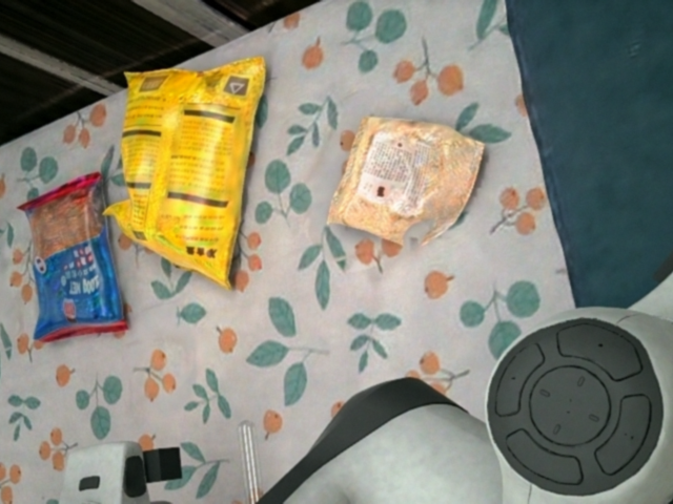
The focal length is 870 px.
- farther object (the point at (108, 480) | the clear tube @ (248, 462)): the clear tube @ (248, 462)
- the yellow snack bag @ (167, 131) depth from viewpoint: 895 millimetres
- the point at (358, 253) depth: 832 millimetres
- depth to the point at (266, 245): 889 millimetres
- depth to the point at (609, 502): 338 millimetres
